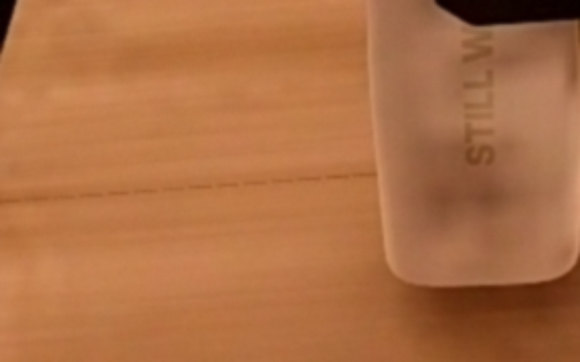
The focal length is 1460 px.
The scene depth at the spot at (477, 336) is 420 mm.
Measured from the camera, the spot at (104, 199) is 485 mm away.
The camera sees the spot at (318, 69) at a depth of 524 mm.
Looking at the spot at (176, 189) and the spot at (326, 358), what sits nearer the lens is the spot at (326, 358).
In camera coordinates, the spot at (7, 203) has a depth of 489 mm.
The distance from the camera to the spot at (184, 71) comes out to 533 mm.
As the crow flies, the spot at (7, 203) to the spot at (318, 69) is 120 mm.
